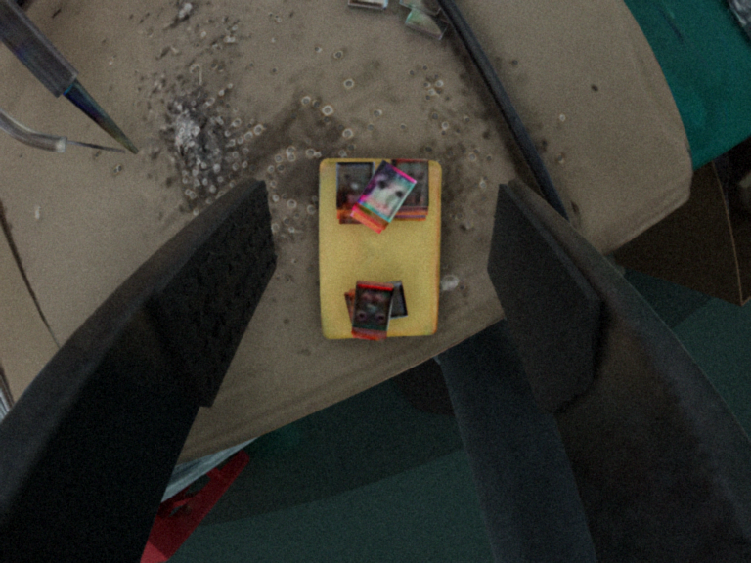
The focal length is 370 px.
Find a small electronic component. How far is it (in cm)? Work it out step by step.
Pixel: (393, 186)
Opposite edges: (364, 224), (399, 170)
Size in pixels = √((399 - 364)² + (224 - 170)²) = 64 px
True size ≈ 1.9 cm
Depth = focal length × true size / size in pixels = 370 × 1.9 / 64 = 11.0 cm
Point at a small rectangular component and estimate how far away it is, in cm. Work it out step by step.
Pixel: (371, 325)
Opposite edges: (353, 308), (391, 313)
Size in pixels = √((391 - 353)² + (313 - 308)²) = 38 px
True size ≈ 1.2 cm
Depth = focal length × true size / size in pixels = 370 × 1.2 / 38 = 11.7 cm
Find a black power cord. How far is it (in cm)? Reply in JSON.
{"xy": [487, 70], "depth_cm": 10.4}
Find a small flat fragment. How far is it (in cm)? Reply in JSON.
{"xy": [423, 22], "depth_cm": 10.6}
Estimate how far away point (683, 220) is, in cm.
53.5
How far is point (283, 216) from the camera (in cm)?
12.6
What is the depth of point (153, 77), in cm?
11.4
